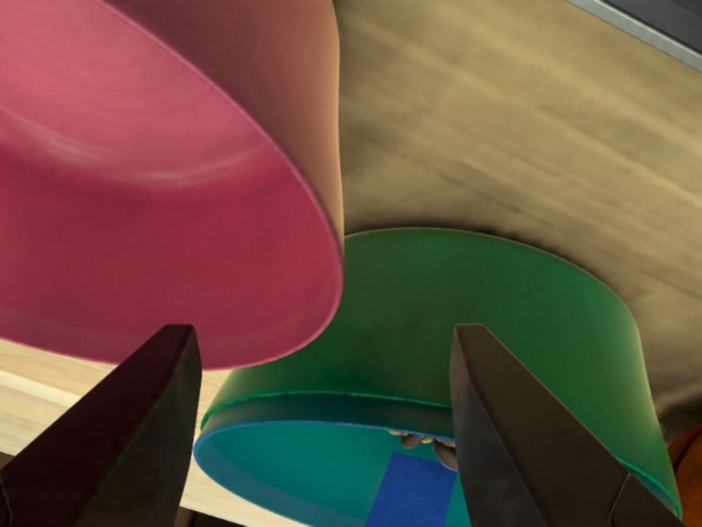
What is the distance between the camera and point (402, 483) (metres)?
0.254m
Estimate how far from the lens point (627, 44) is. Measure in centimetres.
12.9cm
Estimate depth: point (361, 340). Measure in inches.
6.4in
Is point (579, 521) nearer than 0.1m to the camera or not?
Yes
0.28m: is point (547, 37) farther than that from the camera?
No
